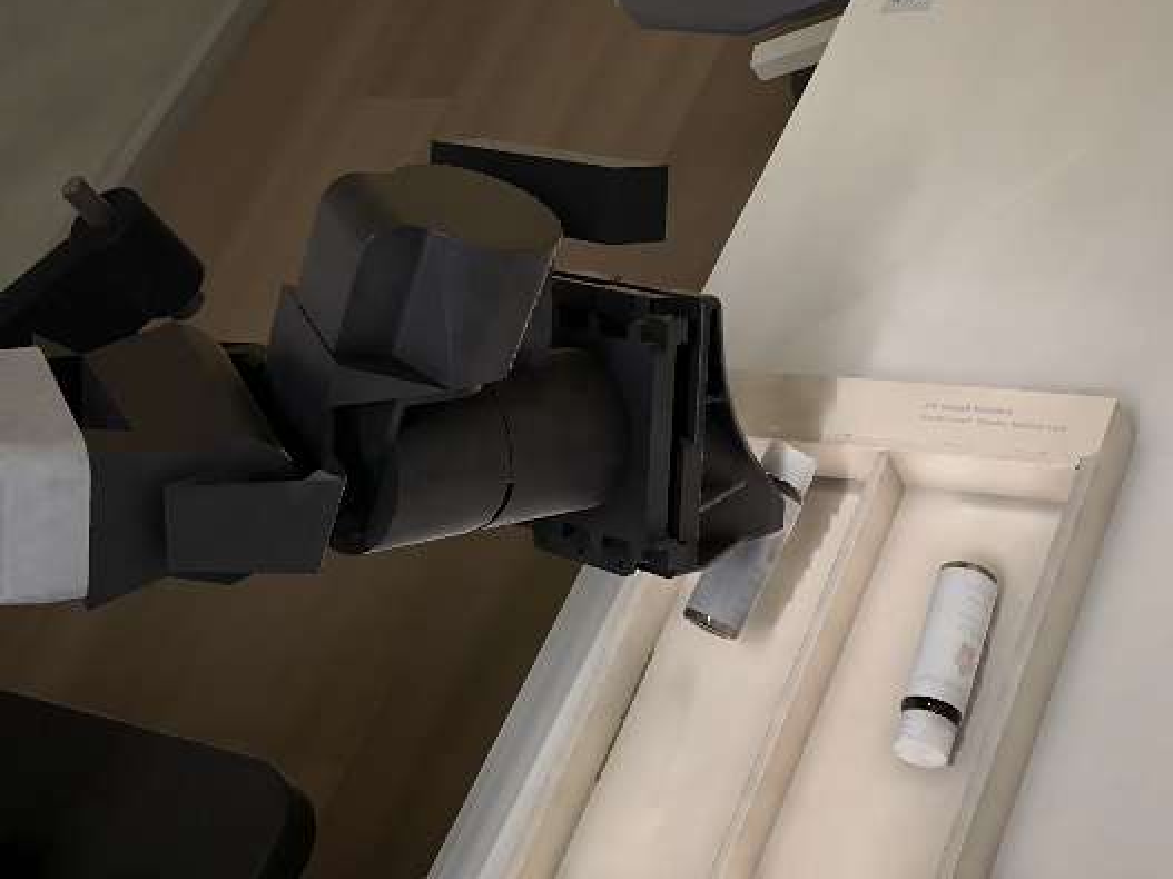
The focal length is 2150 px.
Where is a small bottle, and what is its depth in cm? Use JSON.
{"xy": [940, 637], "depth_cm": 80.6}
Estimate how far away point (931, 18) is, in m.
1.049
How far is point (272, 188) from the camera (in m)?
2.474
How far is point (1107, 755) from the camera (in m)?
0.778
